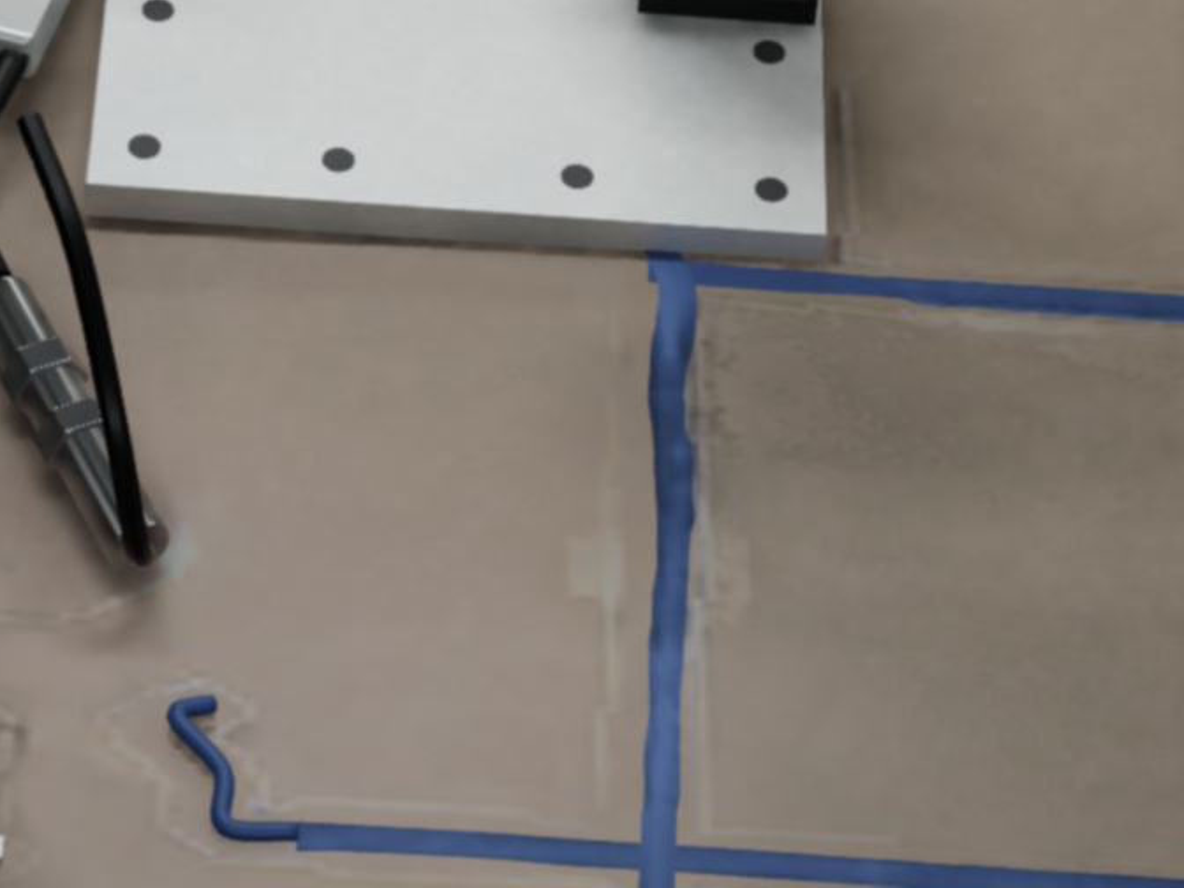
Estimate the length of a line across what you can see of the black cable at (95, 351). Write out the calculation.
Physical size ≈ 14.4 cm
Endpoints: (35, 112), (149, 565)
Size in the image = √((149 − 35)² + (565 − 112)²) = 467 px
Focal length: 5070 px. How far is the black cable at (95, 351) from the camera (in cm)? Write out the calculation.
Depth = focal length × physical size / size in the image = 5070 × 14.4 / 467 = 156.3 cm
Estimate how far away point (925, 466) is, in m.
1.633
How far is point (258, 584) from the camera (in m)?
1.593
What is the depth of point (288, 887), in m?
1.515
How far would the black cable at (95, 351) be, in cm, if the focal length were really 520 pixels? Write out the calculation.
Depth = focal length × physical size / size in the image = 520 × 14.4 / 467 = 16.0 cm
